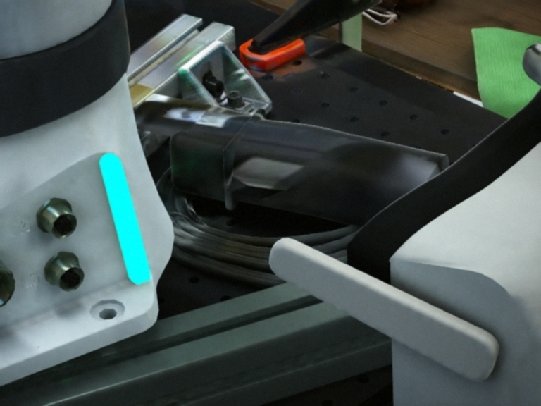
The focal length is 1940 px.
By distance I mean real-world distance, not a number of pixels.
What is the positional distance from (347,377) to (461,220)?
163 millimetres

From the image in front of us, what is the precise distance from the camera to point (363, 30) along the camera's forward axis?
4.694 ft

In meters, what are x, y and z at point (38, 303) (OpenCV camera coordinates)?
(-0.109, 0.047, 0.910)

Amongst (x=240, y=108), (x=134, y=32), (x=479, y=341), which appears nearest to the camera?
(x=479, y=341)

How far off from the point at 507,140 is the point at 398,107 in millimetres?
309

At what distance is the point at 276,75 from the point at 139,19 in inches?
5.65

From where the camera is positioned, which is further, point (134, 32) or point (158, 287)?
point (134, 32)

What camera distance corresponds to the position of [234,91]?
1.174 metres

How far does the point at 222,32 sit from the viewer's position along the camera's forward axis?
3.933 feet

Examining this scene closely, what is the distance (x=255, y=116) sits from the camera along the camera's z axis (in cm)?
109.1

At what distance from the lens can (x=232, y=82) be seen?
119.2cm

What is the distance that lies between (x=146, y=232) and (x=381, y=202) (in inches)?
6.42

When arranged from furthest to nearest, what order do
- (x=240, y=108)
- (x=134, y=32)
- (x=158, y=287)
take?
(x=134, y=32) → (x=240, y=108) → (x=158, y=287)

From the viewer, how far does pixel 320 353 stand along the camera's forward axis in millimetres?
970

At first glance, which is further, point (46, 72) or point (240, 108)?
point (240, 108)

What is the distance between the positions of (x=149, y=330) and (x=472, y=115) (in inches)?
13.01

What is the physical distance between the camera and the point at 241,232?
1.086m

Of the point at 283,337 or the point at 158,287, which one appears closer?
the point at 283,337

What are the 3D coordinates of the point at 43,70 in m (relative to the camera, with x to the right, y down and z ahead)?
(-0.101, -0.059, 0.861)

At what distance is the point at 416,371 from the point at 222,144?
25.2 centimetres

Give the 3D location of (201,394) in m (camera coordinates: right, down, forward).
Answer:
(-0.034, 0.093, 0.944)

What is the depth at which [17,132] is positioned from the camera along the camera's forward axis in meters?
0.868

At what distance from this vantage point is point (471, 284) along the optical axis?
0.817 m
